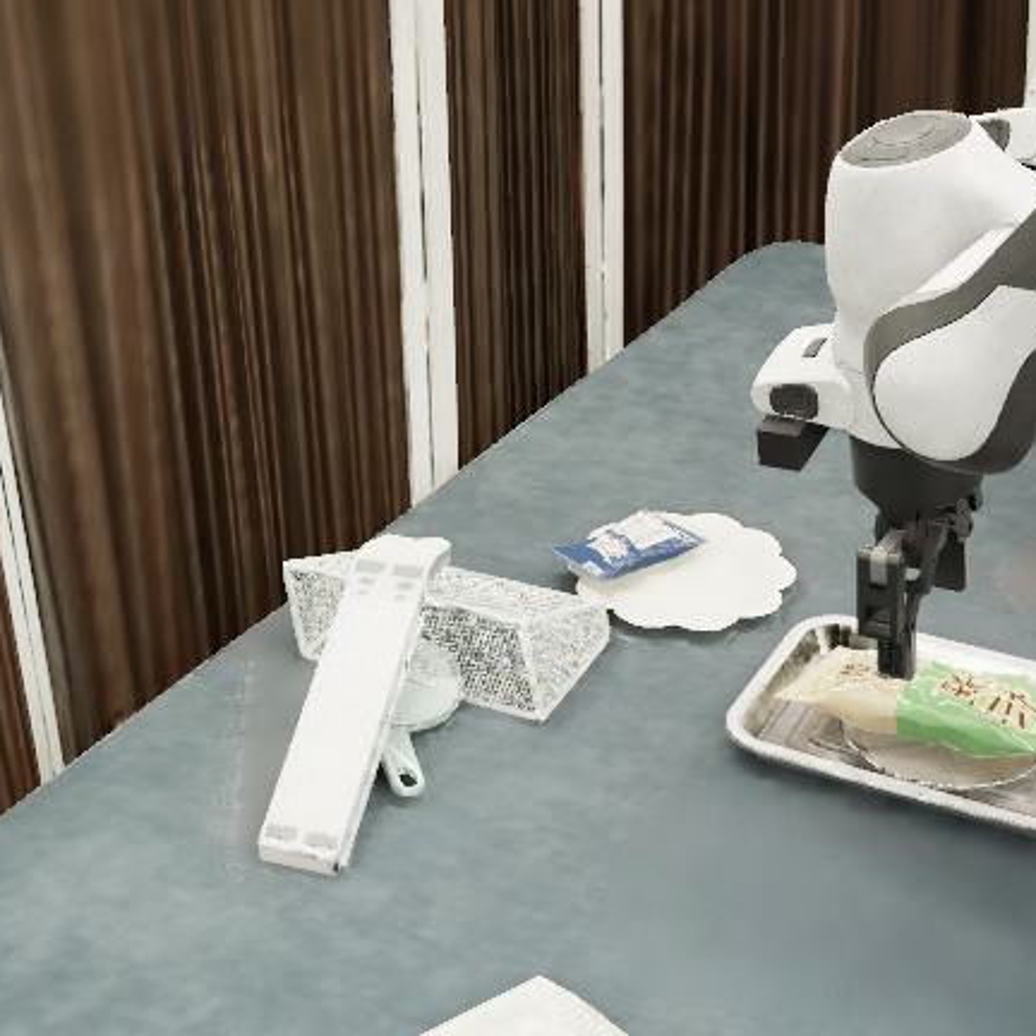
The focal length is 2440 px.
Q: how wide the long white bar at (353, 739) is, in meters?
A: about 0.06 m
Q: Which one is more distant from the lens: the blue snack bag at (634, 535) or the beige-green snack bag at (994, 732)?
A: the blue snack bag
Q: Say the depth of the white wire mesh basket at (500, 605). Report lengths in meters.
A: about 1.69 m
